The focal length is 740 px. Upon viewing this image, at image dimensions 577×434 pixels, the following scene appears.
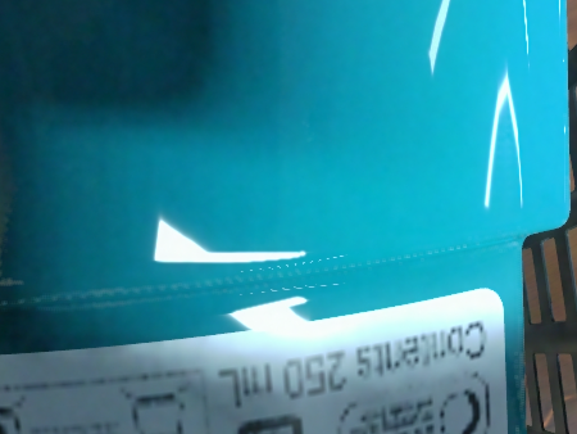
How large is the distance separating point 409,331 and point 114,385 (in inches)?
1.04

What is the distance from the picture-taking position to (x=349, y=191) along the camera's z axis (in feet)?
0.199

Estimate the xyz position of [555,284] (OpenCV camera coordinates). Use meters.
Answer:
(0.142, 0.036, 0.394)

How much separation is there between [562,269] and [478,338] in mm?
166

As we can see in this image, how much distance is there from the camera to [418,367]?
0.222 ft

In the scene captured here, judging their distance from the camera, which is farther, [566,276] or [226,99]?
[566,276]

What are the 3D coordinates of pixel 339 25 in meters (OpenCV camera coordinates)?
(0.004, -0.015, 0.059)

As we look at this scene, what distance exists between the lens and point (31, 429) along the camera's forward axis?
2.43 inches

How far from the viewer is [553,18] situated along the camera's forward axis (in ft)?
0.219

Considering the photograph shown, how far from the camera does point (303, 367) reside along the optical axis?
0.064 m

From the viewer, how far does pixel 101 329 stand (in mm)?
61

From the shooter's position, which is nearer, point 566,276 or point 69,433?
point 69,433

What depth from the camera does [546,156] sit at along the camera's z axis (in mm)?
68

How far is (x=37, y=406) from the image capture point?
0.062m

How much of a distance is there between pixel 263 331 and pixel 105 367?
0.014m

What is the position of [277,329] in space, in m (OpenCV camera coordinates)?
(-0.001, 0.010, 0.063)

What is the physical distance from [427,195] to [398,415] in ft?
0.067

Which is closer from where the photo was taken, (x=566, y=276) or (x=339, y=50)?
(x=339, y=50)

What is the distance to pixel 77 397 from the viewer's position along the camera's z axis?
6.1 centimetres
